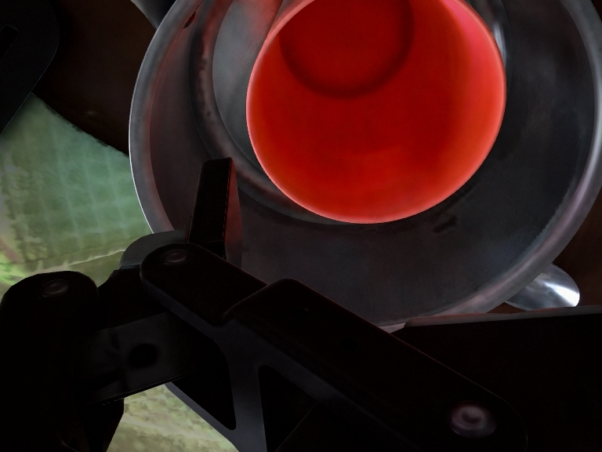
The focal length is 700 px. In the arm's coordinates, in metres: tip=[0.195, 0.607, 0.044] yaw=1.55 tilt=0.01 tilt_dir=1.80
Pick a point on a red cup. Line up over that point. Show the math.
Red cup: at (384, 99)
Spot straight below the gripper: (356, 21)
Gap right in the image: about 0.009 m
Gap up in the image: about -0.028 m
Image right, in the arm's axes = (cos(yaw), sin(yaw)) = (cos(1.55), sin(1.55)) = (0.021, 1.000)
Image up, in the arm's axes = (-sin(yaw), cos(yaw)) = (-1.000, 0.021)
Move = gap right * image right + gap up * image up = 0.009 * (0.021, 1.000) + (-0.028) * (-1.000, 0.021) = (0.028, 0.008) m
New position = tip + move = (0.195, 0.607) + (0.028, 0.008) = (0.223, 0.615) m
Distance to move = sqrt(0.028^2 + 0.008^2) = 0.029 m
Already lined up (within 0.02 m)? 0.029 >= 0.02, so no
